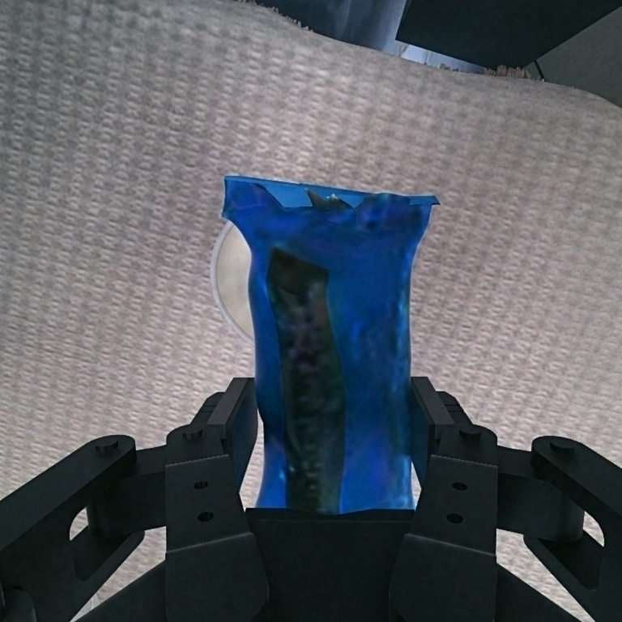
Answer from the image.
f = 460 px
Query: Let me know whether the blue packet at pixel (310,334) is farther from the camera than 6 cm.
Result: Yes
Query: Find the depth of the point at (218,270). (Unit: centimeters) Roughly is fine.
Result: Around 18 cm
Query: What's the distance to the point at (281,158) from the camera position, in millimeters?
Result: Around 246 mm
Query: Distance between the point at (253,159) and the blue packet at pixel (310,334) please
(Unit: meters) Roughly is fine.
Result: Around 0.16 m
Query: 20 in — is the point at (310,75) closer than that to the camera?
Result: Yes
